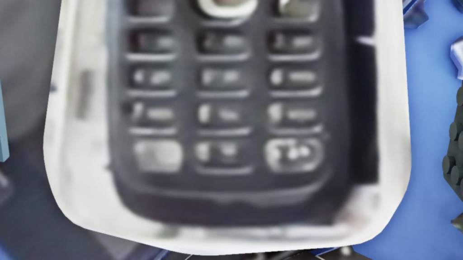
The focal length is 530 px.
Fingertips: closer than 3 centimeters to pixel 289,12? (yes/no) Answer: Yes
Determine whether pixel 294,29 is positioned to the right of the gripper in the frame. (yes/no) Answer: Yes
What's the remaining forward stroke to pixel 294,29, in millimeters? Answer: 6 millimeters
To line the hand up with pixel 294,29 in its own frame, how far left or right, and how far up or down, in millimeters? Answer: Right 13 millimeters, up 11 millimeters
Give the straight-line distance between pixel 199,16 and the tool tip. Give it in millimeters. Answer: 16 millimeters
